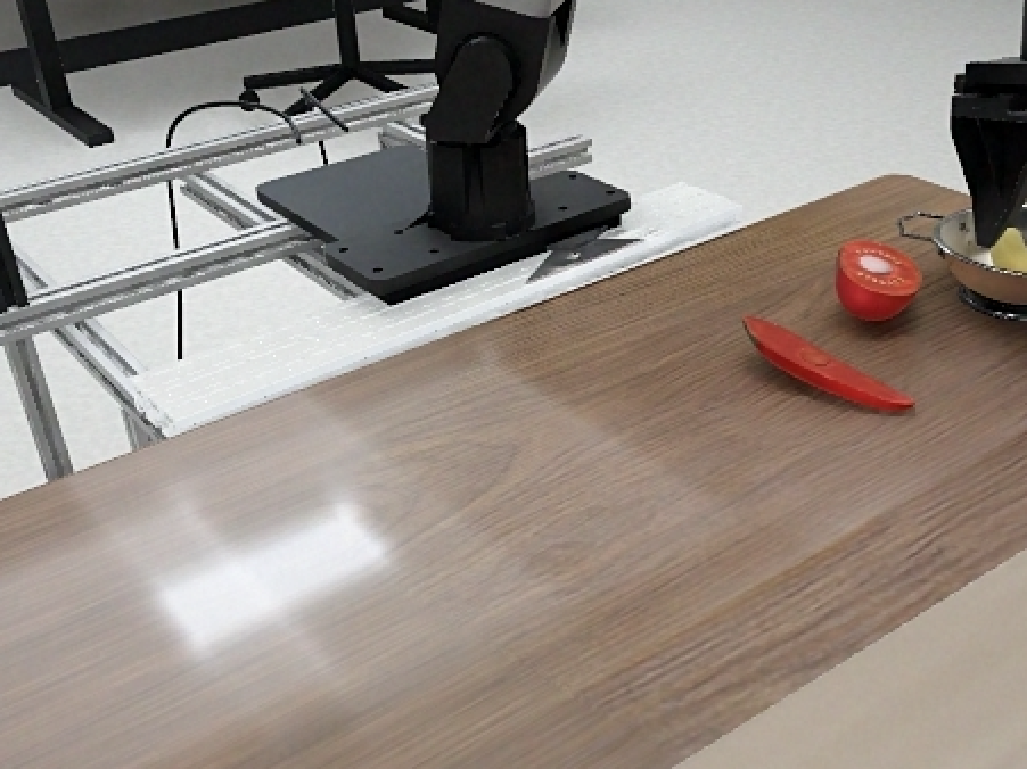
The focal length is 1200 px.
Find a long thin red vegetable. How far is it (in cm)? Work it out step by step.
Pixel: (827, 376)
Edges: (744, 326), (892, 409)
Apparent size = √((892 − 744)² + (409 − 326)²) = 170 px
Real size ≈ 8.7 cm
Depth = focal length × real size / apparent size = 1200 × 8.7 / 170 = 61.4 cm
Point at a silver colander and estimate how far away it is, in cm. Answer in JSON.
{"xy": [973, 274], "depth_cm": 65.3}
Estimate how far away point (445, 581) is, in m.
0.495
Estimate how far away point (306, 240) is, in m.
0.836
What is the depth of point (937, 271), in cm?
72.0
